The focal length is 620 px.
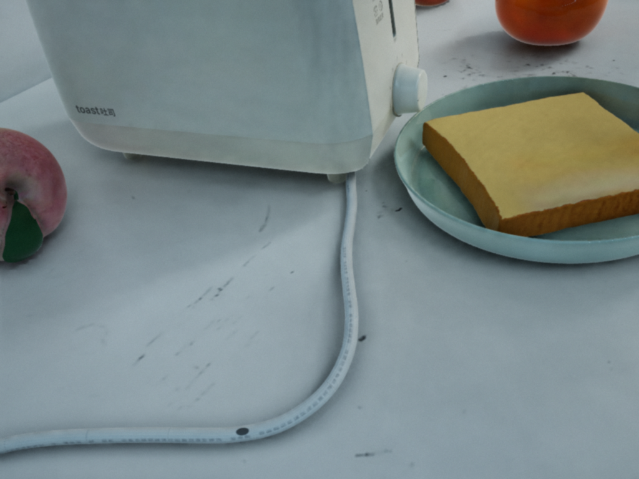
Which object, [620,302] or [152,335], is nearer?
[620,302]

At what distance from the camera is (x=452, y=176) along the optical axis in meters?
0.369

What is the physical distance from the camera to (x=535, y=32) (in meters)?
0.494

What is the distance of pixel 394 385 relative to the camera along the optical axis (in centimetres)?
26.8

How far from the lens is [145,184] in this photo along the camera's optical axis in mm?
426

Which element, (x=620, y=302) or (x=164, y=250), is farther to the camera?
(x=164, y=250)

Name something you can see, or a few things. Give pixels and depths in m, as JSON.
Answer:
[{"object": "white power cord", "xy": [154, 433], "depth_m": 0.257}]

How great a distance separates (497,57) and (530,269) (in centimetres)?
26.5

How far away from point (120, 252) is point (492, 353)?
221 mm

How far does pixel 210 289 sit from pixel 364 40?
156 millimetres

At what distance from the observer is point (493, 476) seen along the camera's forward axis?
0.755 feet

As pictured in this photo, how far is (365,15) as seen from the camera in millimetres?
326

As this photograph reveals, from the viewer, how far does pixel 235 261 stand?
34.8 cm

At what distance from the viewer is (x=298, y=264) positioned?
34.0 centimetres

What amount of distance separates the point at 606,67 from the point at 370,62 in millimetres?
239

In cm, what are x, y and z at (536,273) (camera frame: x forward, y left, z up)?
(31.0, -10.9, -1.7)

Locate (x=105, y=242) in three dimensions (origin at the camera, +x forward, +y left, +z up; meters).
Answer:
(0.379, 0.131, -0.002)
